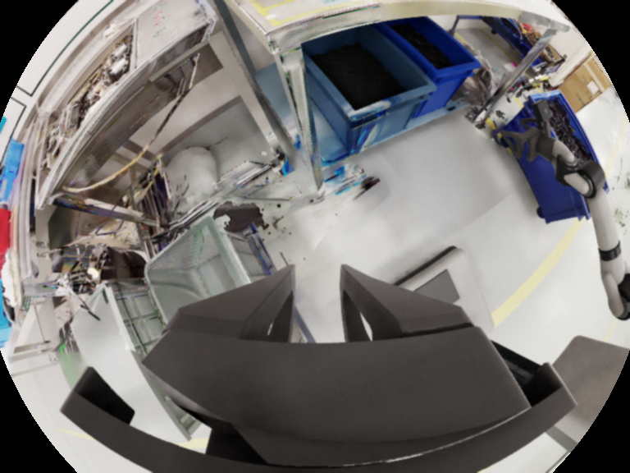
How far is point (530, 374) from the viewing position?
0.32 metres

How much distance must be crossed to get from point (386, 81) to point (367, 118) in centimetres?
28.2

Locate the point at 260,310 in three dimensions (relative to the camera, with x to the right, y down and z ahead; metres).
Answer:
(-0.013, 0.018, 0.052)

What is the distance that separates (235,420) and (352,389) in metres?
0.02

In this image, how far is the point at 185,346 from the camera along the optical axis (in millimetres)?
35

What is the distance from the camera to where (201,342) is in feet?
0.12

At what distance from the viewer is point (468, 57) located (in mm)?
567

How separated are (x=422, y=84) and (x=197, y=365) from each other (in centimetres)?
89.9

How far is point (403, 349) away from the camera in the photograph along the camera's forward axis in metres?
0.04

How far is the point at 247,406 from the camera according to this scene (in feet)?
0.09

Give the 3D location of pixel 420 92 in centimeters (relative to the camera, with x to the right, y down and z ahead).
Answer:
(34.0, -46.5, 59.1)

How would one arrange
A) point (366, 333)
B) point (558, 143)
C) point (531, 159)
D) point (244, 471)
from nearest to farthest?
point (244, 471) < point (366, 333) < point (558, 143) < point (531, 159)

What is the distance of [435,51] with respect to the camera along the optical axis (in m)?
0.68

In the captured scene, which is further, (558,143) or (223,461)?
(558,143)

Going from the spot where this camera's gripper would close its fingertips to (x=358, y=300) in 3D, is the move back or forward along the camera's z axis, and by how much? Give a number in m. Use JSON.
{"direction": "back", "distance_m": 0.044}

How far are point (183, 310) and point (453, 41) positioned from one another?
1.13 meters

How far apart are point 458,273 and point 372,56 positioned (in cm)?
99.5

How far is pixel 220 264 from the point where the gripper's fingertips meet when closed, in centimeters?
98.3

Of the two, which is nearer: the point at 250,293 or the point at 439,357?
the point at 439,357

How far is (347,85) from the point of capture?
74.5 centimetres

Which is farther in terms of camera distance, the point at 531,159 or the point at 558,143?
the point at 531,159

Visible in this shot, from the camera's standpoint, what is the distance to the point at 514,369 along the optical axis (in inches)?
14.91

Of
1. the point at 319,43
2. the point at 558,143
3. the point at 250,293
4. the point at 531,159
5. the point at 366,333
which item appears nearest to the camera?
the point at 250,293

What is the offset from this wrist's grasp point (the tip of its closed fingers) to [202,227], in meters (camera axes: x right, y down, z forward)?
(-0.358, -0.050, 0.552)

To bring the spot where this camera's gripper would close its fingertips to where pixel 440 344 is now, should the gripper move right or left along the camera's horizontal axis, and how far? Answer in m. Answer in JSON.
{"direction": "right", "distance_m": 0.022}

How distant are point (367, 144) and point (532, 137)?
0.66m

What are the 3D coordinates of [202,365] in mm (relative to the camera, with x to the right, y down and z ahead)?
(-20, 23, 33)
